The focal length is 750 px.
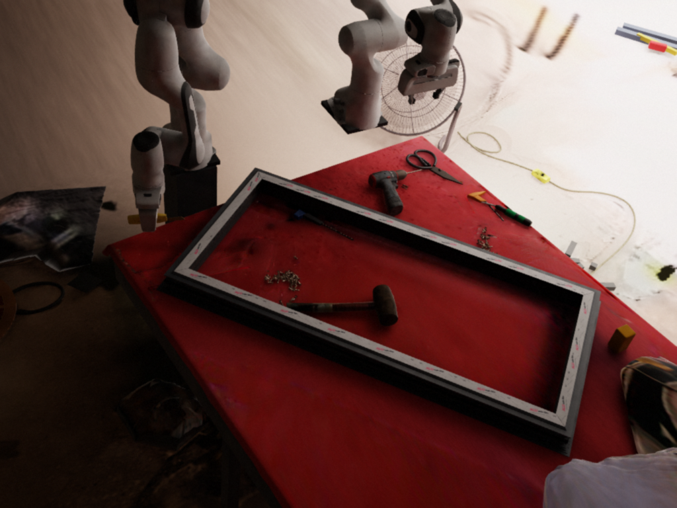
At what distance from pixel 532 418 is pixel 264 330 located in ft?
2.428

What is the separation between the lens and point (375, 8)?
2473 millimetres

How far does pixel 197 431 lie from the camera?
9.002 ft

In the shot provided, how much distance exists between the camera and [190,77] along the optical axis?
7.187 feet

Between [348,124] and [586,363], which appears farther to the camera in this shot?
[348,124]

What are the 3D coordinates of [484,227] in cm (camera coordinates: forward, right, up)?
(246.9, 48.3, 8.8)

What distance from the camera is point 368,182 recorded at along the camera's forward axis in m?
2.555

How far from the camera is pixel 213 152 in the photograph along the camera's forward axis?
248.7 cm

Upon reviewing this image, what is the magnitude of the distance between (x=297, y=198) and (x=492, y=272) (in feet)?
2.179

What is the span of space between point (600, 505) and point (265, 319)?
0.946 metres

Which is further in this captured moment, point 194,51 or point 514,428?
point 194,51

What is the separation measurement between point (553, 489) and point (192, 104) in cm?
132.6

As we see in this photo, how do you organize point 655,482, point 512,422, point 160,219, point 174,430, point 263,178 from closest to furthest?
point 655,482, point 512,422, point 160,219, point 263,178, point 174,430

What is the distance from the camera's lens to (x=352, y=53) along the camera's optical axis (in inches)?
97.13

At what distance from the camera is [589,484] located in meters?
1.677

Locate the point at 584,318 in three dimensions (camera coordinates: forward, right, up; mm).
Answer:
(2151, 705, -185)

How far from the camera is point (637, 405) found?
6.487ft

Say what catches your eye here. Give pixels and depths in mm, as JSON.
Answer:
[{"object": "mallet", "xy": [379, 303], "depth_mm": 2113}, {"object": "yellow block", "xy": [627, 336], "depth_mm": 2103}]
